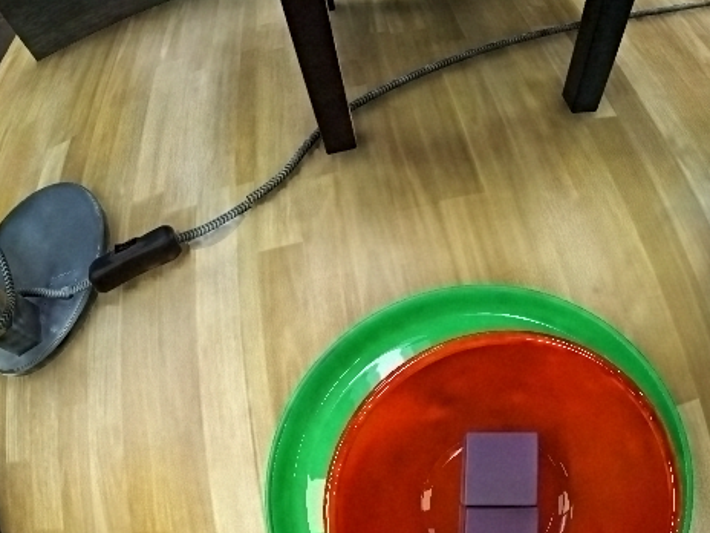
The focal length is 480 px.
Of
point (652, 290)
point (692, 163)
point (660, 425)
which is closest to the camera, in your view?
point (660, 425)

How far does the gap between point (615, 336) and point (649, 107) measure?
19.5cm

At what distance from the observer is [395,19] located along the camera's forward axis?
1.139ft

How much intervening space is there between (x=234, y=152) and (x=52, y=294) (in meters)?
0.151

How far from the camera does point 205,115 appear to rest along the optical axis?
331 mm

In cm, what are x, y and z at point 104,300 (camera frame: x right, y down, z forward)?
(-16.1, 1.9, 27.7)

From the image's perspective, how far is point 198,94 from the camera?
34.5cm

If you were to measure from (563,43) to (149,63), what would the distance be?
349 millimetres

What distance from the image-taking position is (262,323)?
0.824 ft

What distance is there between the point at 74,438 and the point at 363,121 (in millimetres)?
267

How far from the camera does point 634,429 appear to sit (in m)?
0.128

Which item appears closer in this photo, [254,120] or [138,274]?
[138,274]

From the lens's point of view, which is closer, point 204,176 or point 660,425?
point 660,425

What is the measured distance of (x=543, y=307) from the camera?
0.192 meters

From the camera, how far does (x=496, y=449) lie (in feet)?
0.480

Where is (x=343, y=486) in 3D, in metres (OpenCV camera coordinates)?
(-0.005, 0.065, 0.132)

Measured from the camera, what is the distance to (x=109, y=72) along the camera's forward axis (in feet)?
1.281
